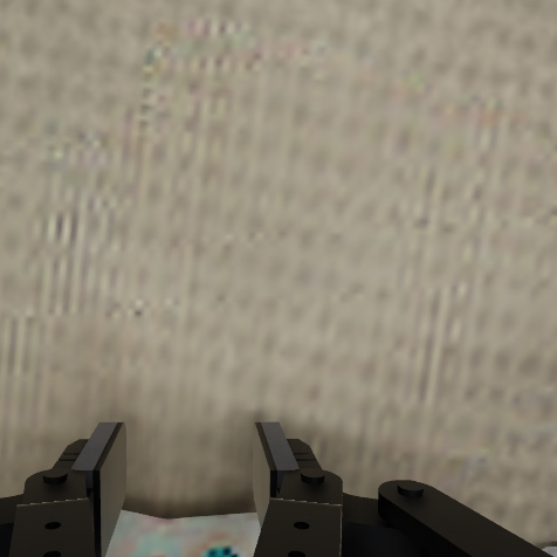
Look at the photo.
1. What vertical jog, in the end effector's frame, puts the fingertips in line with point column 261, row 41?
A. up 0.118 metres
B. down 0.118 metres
A
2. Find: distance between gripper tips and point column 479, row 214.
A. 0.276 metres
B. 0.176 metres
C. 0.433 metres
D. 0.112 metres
D
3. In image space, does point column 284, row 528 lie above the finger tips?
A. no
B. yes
A
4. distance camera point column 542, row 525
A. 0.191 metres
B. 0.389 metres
A
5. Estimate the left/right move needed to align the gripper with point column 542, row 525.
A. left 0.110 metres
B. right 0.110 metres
B
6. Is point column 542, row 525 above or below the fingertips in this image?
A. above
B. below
B
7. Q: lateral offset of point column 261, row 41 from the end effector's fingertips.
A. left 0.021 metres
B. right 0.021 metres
B
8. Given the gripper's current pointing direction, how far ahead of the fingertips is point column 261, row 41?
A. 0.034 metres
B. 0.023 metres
B
